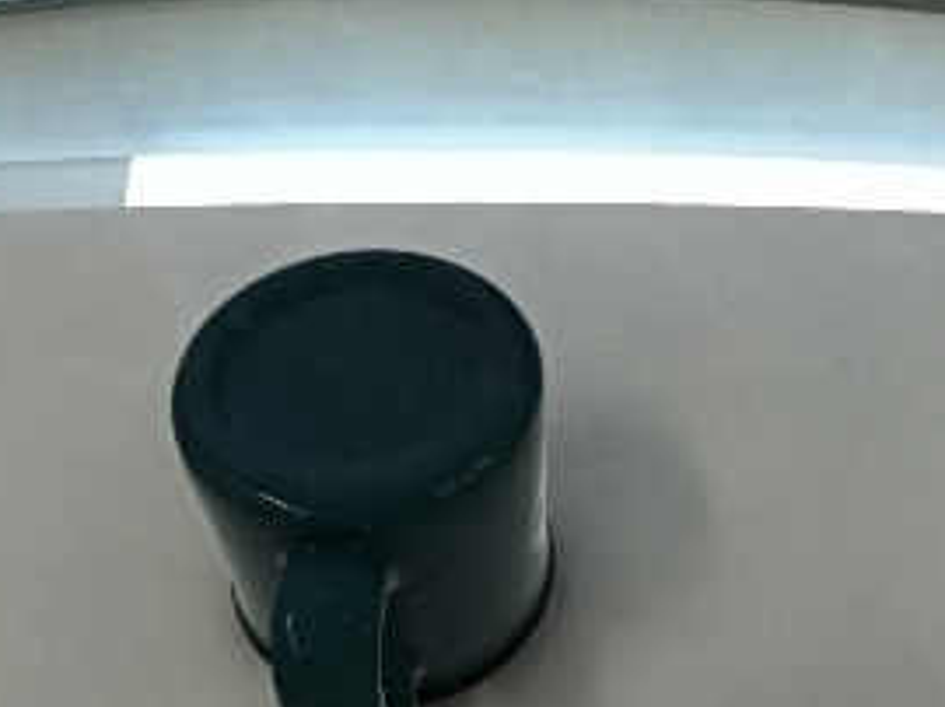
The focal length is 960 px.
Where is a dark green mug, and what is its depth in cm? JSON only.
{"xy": [376, 390], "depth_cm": 23.2}
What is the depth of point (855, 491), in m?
0.320
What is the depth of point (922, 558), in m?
0.299
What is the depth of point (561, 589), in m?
0.293
